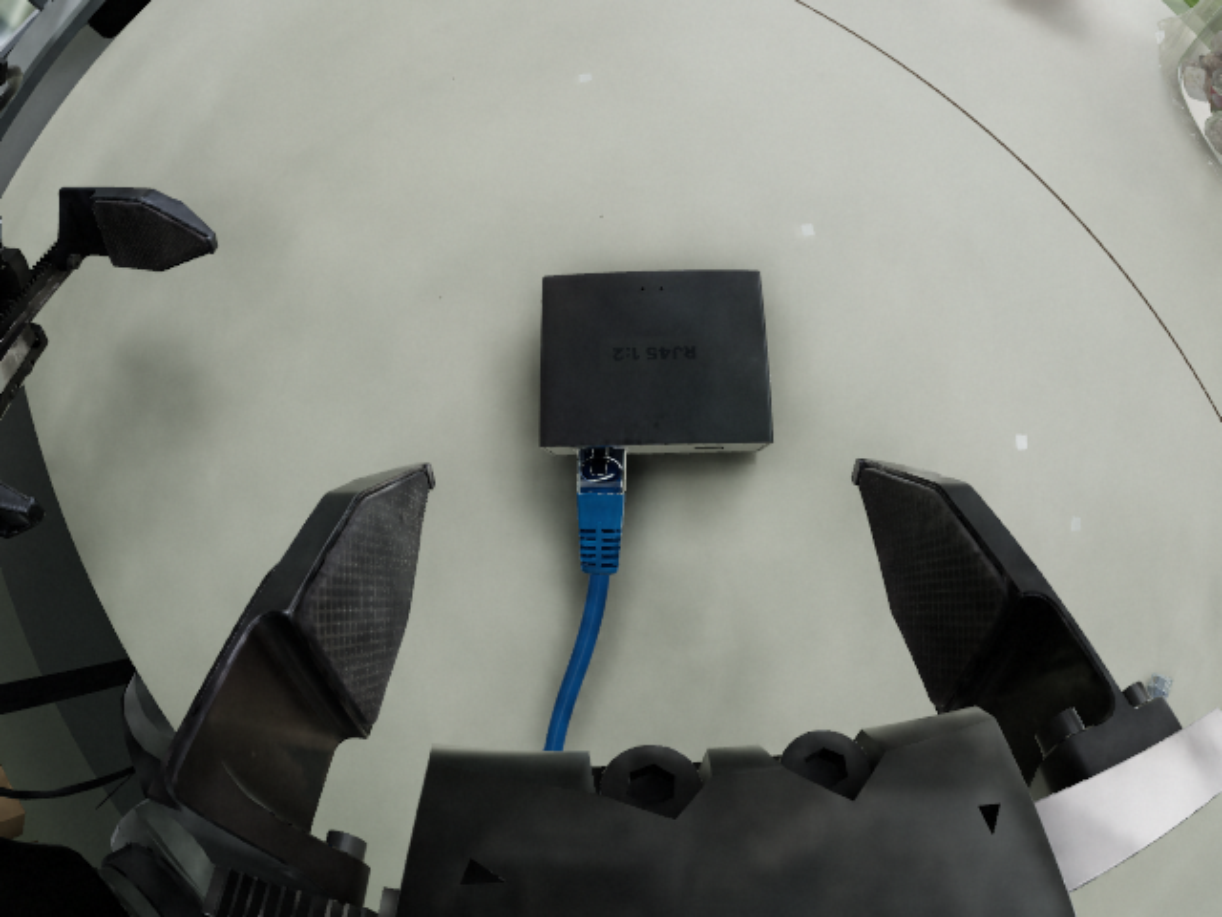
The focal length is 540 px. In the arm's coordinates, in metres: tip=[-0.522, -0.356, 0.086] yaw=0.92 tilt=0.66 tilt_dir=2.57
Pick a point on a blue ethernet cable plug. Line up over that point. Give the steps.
Blue ethernet cable plug: pixel (594, 482)
Spot straight below the gripper: (649, 481)
Error right in the picture ≈ -0.014 m
Error up in the picture ≈ -0.001 m
Picture right, in the arm's axes = (cos(yaw), sin(yaw)) = (cos(0.92), sin(0.92)) = (0.606, 0.796)
Picture up, in the arm's axes = (-sin(yaw), cos(yaw)) = (-0.796, 0.606)
Move = error right × picture right + error up × picture up = -0.014 × (0.606, 0.796) + (-0.001) × (-0.796, 0.606) = (-0.008, -0.012) m
Target = tip + move = (-0.522, -0.356) + (-0.008, -0.012) = (-0.530, -0.368) m
Distance to move = √((-0.008)² + (-0.012)²) = 0.014 m
Lined up to begin with (within 0.02 m)? 0.014 < 0.02, so yes
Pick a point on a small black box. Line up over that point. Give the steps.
Small black box: pixel (659, 362)
Spot straight below the gripper: (649, 481)
Error right in the picture ≈ 0.003 m
Error up in the picture ≈ 0.027 m
Picture right, in the arm's axes = (cos(yaw), sin(yaw)) = (cos(0.92), sin(0.92)) = (0.606, 0.796)
Picture up, in the arm's axes = (-sin(yaw), cos(yaw)) = (-0.796, 0.606)
Move = error right × picture right + error up × picture up = 0.003 × (0.606, 0.796) + 0.027 × (-0.796, 0.606) = (-0.020, 0.019) m
Target = tip + move = (-0.522, -0.356) + (-0.020, 0.019) = (-0.542, -0.337) m
Distance to move = √((-0.020)² + 0.019²) = 0.028 m
Lined up to begin with (within 0.02 m)? 0.028 ≥ 0.02, so no
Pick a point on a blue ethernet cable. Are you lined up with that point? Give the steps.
Blue ethernet cable: pixel (592, 595)
Spot straight below the gripper: (649, 481)
Error right in the picture ≈ -0.015 m
Error up in the picture ≈ -0.029 m
Picture right, in the arm's axes = (cos(yaw), sin(yaw)) = (cos(0.92), sin(0.92)) = (0.606, 0.796)
Picture up, in the arm's axes = (-sin(yaw), cos(yaw)) = (-0.796, 0.606)
Move = error right × picture right + error up × picture up = -0.015 × (0.606, 0.796) + (-0.029) × (-0.796, 0.606) = (0.014, -0.030) m
Target = tip + move = (-0.522, -0.356) + (0.014, -0.030) = (-0.508, -0.386) m
Distance to move = √(0.014² + (-0.030)²) = 0.033 m
Lined up (within 0.02 m)? 0.033 ≥ 0.02, so no
